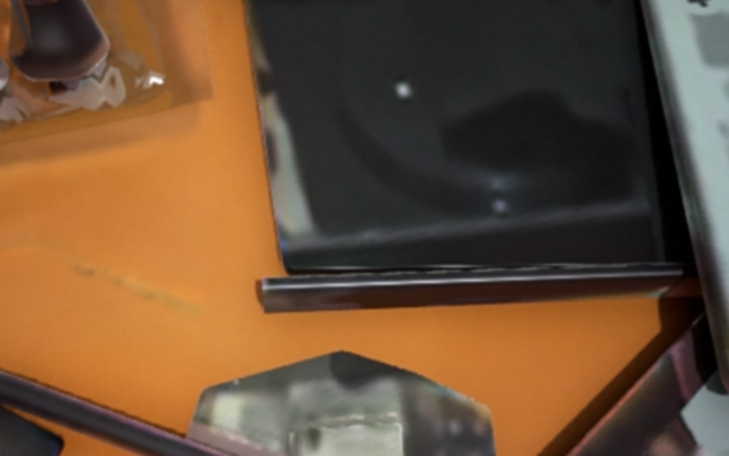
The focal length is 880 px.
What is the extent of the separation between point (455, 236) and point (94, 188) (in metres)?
0.067

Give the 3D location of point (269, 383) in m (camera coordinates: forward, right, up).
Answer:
(0.141, -0.016, -0.025)

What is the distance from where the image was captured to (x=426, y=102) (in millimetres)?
171

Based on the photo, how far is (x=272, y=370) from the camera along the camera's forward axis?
14.2 centimetres

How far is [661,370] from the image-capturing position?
0.141 m

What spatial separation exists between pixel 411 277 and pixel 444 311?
11 mm

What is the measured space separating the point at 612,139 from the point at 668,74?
0.015 meters

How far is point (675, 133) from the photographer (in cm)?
16.2

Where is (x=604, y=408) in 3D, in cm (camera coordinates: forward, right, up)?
(14.5, 3.9, -3.0)

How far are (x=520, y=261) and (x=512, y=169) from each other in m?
0.019

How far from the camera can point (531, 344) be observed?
0.150m

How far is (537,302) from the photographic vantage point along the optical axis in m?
0.154

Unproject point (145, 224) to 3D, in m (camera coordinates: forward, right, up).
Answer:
(0.157, -0.040, 0.001)

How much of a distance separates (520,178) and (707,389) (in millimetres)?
48

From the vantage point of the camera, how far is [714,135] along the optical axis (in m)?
0.160

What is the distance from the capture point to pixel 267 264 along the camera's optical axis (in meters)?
0.154

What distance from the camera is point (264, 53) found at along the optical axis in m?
0.174
